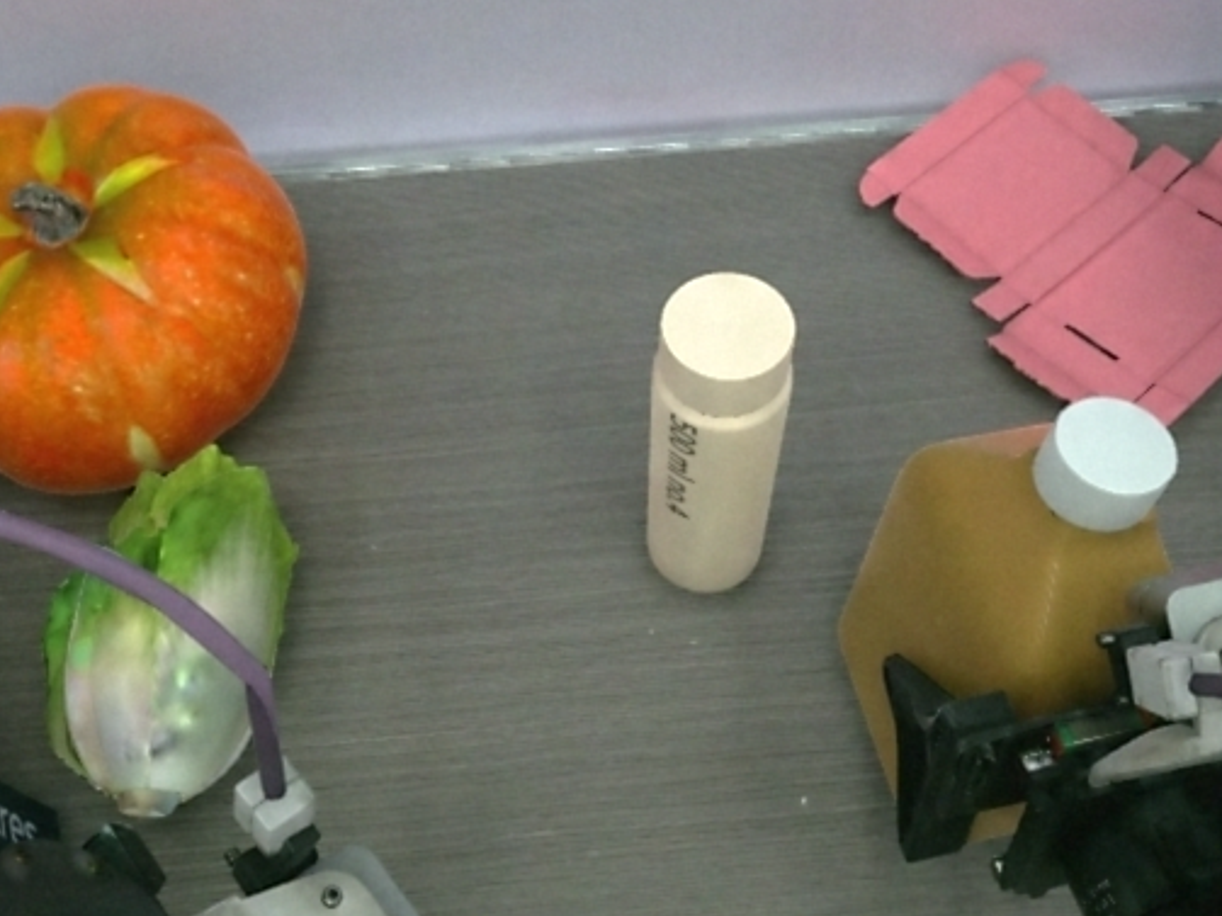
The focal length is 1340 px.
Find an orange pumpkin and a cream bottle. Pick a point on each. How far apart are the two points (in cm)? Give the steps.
Orange pumpkin: at (151, 263), depth ≈ 66.5 cm
Cream bottle: at (696, 538), depth ≈ 63.4 cm
Offset in the image plane ≈ 29.8 cm
Depth offset = 66.5 − 63.4 = 3.1 cm
Straight-line distance = √(offset in the image plane² + depth offset²) = √(29.8² + 3.1²) = 30.0 cm
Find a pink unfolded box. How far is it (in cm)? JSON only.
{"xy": [1101, 224], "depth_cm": 79.4}
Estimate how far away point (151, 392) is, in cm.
66.1
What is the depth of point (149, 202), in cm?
68.0
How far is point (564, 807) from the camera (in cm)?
63.2
